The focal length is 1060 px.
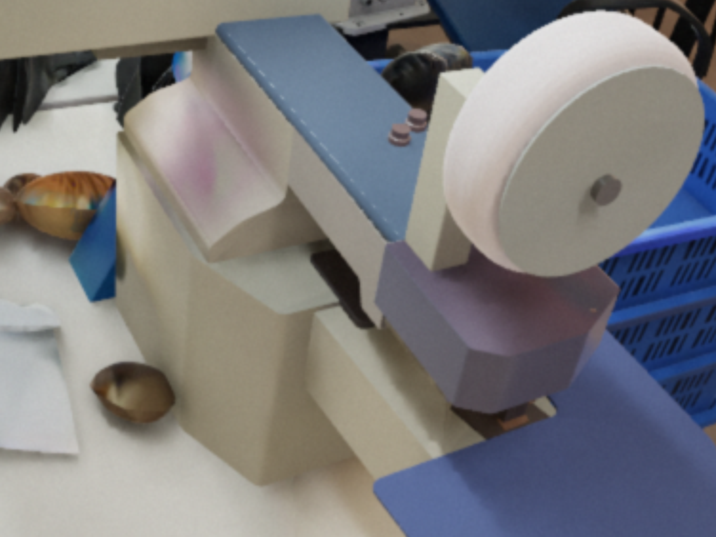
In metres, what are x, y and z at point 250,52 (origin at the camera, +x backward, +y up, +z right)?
(-0.775, 0.156, -0.077)

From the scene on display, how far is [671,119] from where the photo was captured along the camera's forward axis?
0.52 meters

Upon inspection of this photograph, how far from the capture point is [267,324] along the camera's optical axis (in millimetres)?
743

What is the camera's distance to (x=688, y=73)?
51.4cm

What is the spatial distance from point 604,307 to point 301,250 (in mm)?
260

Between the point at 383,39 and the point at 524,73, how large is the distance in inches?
41.28

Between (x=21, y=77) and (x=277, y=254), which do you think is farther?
(x=21, y=77)

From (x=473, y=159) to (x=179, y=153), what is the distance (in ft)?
1.21

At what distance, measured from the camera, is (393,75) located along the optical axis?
3.836ft

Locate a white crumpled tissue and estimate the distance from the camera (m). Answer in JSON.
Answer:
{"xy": [21, 379], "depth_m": 0.874}

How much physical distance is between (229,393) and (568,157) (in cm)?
39.7

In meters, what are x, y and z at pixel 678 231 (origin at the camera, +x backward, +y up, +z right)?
(-1.196, 0.042, 0.367)

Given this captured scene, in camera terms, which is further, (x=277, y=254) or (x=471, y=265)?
(x=277, y=254)

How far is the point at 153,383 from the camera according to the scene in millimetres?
868

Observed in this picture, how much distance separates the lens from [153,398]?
85.3 cm

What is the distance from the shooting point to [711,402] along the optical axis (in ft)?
5.10

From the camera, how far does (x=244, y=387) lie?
794mm

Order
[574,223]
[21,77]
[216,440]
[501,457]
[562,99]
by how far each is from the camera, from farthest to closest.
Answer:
[21,77] → [216,440] → [501,457] → [574,223] → [562,99]
